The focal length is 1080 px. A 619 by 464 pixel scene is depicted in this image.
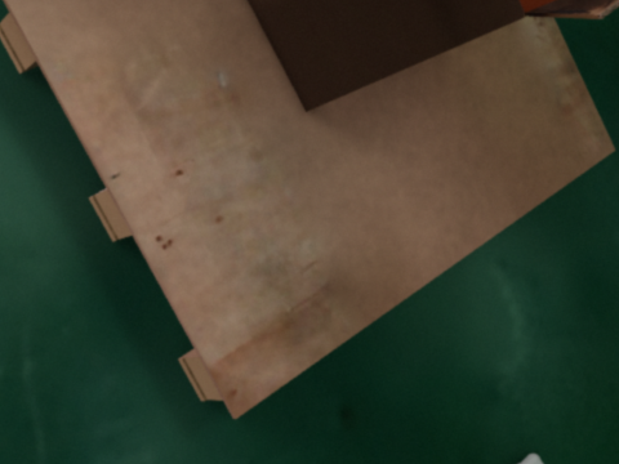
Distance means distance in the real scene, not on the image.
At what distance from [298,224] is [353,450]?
0.502 metres

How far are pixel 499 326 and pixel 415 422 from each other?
0.303 metres

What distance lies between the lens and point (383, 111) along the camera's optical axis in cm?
208.0

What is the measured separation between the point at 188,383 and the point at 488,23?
0.888 metres

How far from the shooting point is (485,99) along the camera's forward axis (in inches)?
86.84

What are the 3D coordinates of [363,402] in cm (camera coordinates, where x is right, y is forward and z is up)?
(10.9, 218.1, -34.4)

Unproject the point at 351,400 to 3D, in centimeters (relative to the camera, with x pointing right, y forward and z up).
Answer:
(8.5, 216.9, -33.7)

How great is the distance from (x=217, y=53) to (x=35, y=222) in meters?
0.434

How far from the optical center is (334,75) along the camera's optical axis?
6.131 ft

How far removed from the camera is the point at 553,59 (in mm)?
2310

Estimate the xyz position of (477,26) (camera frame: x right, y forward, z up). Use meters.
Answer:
(0.242, 1.540, 0.295)

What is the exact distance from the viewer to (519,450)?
7.741 feet

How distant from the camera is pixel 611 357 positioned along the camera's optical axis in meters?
2.523

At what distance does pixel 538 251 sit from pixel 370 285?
0.592 meters

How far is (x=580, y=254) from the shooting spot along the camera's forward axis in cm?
251.1

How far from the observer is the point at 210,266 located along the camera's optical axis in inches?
73.59

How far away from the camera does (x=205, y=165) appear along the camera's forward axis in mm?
1885
